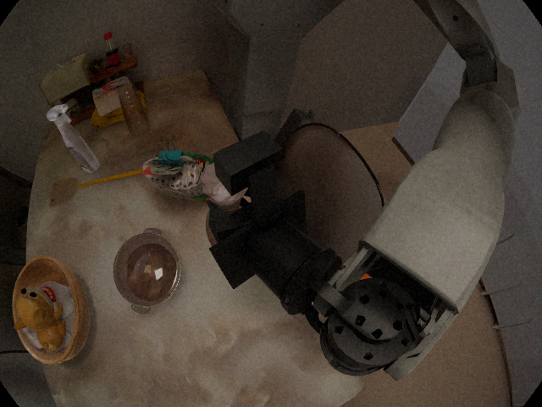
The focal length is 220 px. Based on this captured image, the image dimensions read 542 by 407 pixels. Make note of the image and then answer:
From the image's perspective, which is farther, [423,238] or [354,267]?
[354,267]

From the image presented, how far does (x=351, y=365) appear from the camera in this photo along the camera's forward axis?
12.1 centimetres

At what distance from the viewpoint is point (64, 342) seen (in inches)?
10.74

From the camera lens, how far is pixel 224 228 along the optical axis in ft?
0.63

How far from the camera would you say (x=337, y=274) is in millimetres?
153

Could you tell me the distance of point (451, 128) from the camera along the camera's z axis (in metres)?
0.16

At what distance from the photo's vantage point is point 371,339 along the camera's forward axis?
0.333 ft

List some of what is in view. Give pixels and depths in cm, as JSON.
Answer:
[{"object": "white spray bottle", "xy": [69, 137], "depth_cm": 40.8}, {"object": "yellow toy dog", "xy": [41, 306], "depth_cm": 25.0}, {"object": "round light-brown bowl", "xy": [35, 271], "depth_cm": 31.7}, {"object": "translucent lidded pot", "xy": [141, 259], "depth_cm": 36.8}, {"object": "tall transparent cup", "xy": [132, 110], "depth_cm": 54.4}, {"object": "cream tissue box", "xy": [68, 75], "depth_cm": 45.9}]

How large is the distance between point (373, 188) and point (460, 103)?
31.2 centimetres

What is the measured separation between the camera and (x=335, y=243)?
0.63m

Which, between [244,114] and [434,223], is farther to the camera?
[244,114]

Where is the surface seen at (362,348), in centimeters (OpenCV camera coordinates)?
(5.4, 8.5, 10.5)

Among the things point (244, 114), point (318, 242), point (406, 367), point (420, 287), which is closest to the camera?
point (406, 367)

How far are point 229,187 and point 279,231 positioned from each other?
0.197 ft

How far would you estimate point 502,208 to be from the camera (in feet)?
0.33

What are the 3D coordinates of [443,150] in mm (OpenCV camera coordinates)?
(153, -47, 153)

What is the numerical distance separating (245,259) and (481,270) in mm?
188

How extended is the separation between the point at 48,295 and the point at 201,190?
48.5 cm
